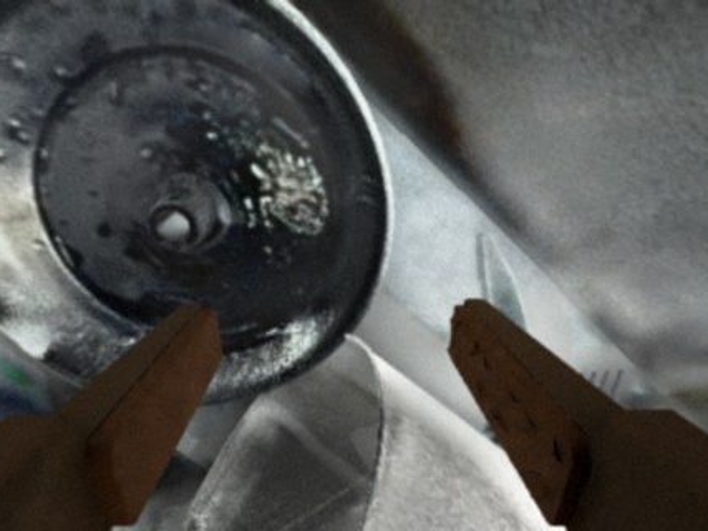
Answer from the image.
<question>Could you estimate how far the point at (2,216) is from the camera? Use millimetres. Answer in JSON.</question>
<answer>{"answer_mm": 141}</answer>
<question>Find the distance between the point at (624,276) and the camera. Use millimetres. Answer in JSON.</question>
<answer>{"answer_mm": 184}</answer>
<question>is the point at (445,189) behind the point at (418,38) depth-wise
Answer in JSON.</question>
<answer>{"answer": true}</answer>
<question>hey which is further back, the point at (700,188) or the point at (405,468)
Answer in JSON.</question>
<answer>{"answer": "point at (700,188)"}</answer>
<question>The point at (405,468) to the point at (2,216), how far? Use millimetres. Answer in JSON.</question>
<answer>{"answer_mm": 199}</answer>
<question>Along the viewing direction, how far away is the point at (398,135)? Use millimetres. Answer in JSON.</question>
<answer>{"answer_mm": 160}</answer>
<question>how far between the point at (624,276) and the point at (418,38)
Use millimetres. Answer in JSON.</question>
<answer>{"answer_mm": 154}</answer>
